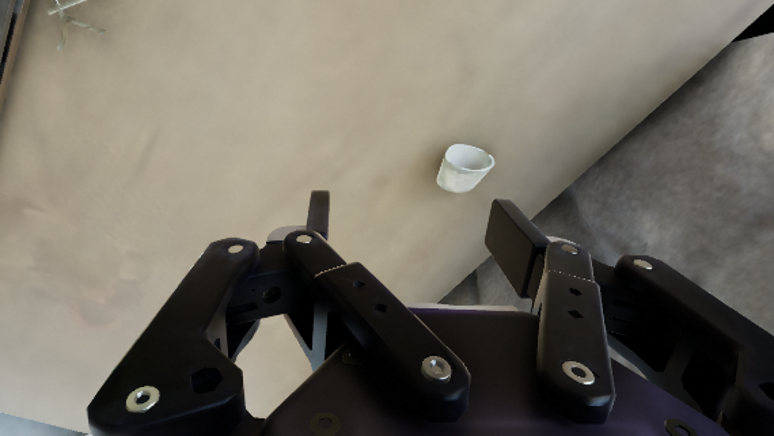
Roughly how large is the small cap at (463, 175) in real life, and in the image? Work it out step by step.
True span ≈ 2.8 cm
Opposite edges: (458, 192), (473, 146)
Apparent span = sqrt((473 - 458)^2 + (192 - 146)^2) = 48 px
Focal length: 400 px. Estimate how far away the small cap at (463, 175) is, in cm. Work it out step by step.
Depth = focal length * true span / apparent span = 400 * 2.8 / 48 = 23.3 cm
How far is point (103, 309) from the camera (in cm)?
32.2
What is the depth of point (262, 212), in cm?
26.3
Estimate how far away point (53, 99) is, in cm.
22.0
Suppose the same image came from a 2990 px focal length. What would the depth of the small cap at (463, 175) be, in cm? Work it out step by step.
Depth = focal length * true span / apparent span = 2990 * 2.8 / 48 = 174.4 cm
